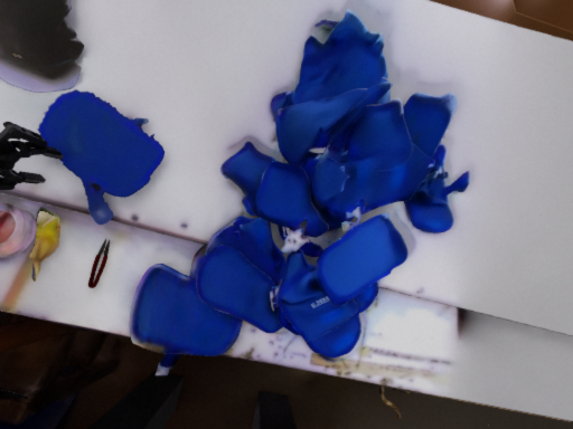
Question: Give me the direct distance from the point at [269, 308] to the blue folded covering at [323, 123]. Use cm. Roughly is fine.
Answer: 44

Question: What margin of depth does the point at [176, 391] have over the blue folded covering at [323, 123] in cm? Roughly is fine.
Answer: 50

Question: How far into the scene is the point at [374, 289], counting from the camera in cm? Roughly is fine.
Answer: 60

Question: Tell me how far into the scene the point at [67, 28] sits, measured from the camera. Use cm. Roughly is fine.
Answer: 65

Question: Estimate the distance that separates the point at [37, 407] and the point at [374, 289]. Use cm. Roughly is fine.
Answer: 104

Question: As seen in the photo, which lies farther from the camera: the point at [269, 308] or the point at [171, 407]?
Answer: point at [171, 407]

